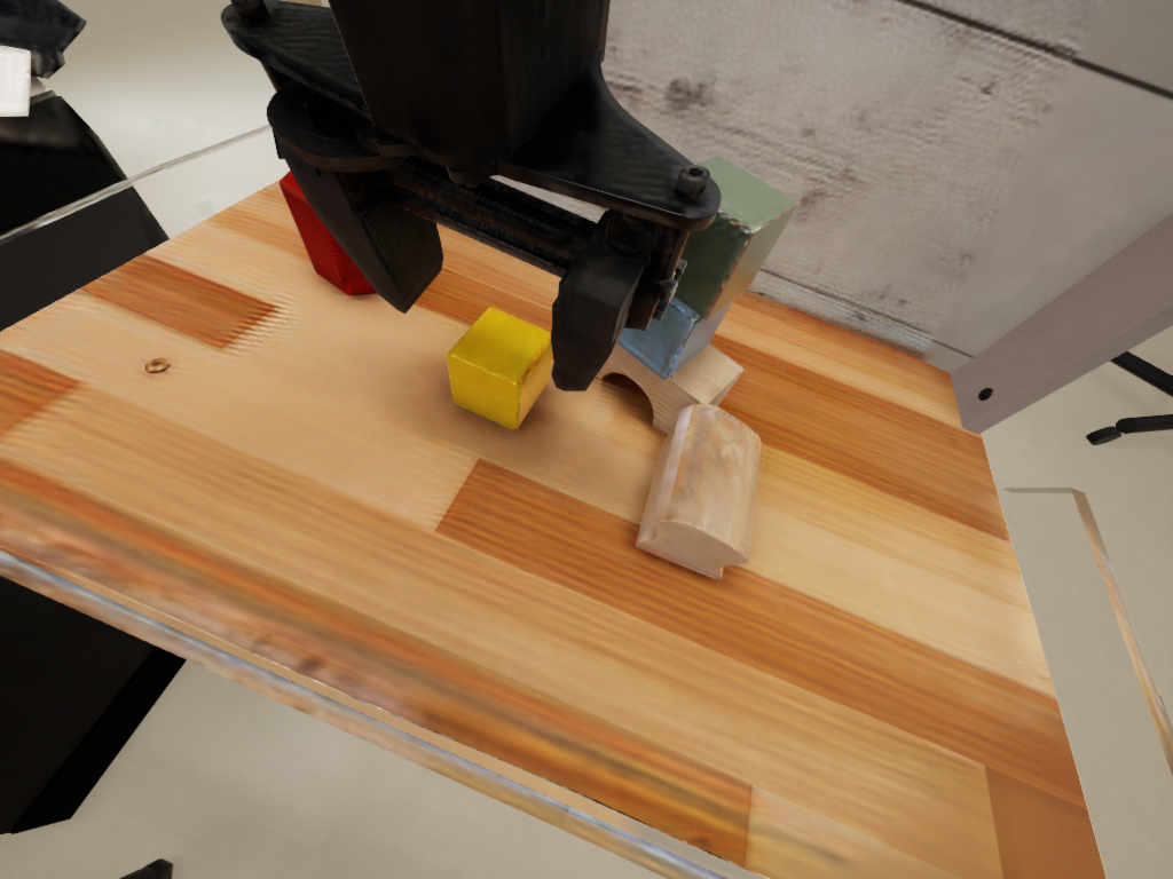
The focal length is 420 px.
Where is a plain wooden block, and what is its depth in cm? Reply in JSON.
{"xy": [710, 446], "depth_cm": 13.9}
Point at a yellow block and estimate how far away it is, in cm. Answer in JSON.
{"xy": [500, 385], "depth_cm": 14.4}
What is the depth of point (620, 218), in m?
0.081
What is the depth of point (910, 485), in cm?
18.8
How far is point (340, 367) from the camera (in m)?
0.166
